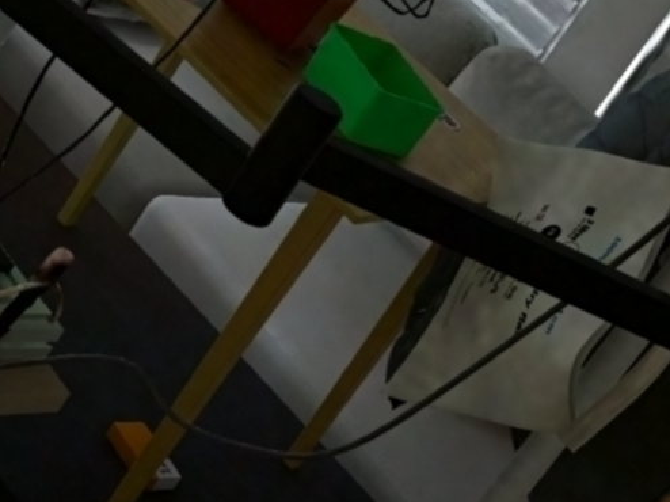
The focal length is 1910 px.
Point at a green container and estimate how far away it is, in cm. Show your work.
Pixel: (373, 107)
Edge pixels: (326, 34), (413, 147)
Size in the image = sqrt((413 - 326)**2 + (147 - 34)**2) = 143 px
True size ~ 16.4 cm
Depth = focal length * true size / size in the image = 1910 * 16.4 / 143 = 219.0 cm
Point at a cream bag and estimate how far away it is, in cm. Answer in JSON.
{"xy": [559, 182], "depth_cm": 212.5}
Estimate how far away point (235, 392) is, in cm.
264.3
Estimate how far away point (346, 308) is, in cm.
302.8
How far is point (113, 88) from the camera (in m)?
1.003
